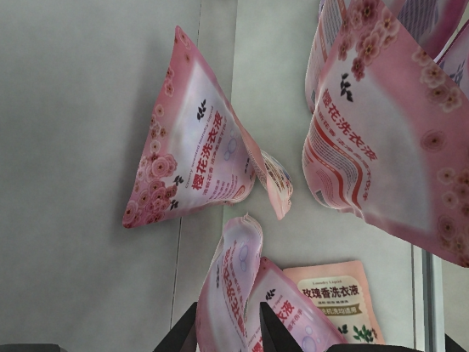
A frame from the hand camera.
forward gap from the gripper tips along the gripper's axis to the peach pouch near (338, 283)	12.3 cm.
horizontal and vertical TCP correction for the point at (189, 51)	Left by 2.9 cm, then up by 16.4 cm.
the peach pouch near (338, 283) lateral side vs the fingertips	Right.
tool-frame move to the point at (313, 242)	Right by 12.2 cm, then down by 3.6 cm, then forward by 15.7 cm.
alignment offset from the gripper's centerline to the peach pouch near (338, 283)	Right by 14.3 cm, then down by 7.7 cm.
